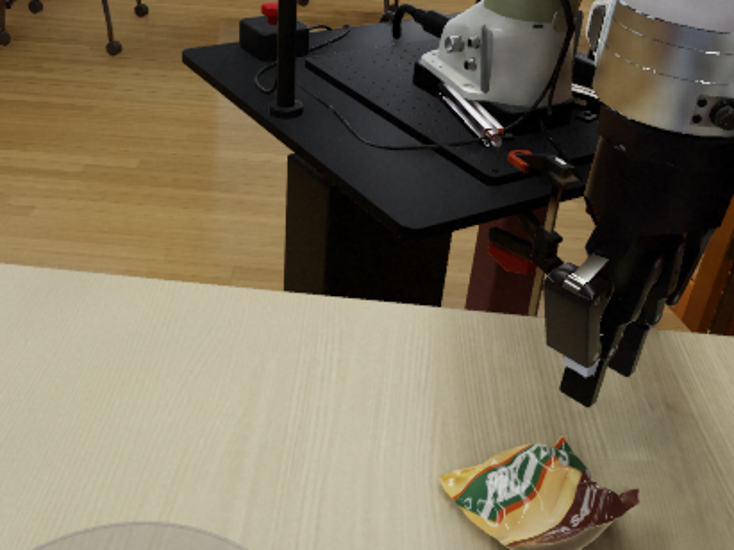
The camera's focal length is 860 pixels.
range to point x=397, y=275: 66.7in
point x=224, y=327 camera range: 31.5in
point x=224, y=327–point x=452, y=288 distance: 56.9in
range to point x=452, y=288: 86.7in
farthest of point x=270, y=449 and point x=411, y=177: Point x=411, y=177
